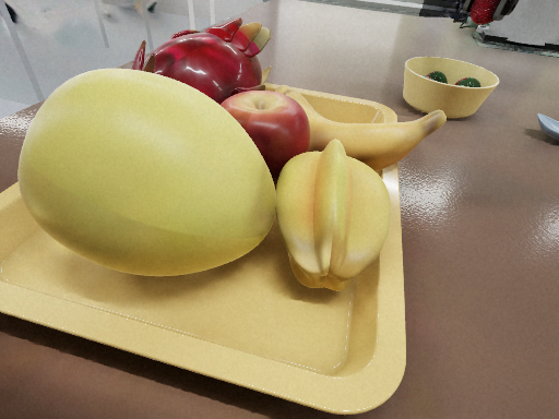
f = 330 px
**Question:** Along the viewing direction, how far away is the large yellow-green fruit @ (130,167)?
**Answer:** About 137 mm

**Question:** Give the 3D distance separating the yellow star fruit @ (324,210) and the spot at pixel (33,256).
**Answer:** About 191 mm

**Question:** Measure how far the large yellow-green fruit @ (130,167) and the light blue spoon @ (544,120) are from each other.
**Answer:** About 488 mm

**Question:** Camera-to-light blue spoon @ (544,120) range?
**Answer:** About 410 mm

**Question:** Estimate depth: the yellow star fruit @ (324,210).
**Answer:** About 180 mm

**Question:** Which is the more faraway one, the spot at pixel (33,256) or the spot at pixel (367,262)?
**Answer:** The spot at pixel (33,256)

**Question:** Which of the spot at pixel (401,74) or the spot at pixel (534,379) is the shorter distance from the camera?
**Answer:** The spot at pixel (534,379)

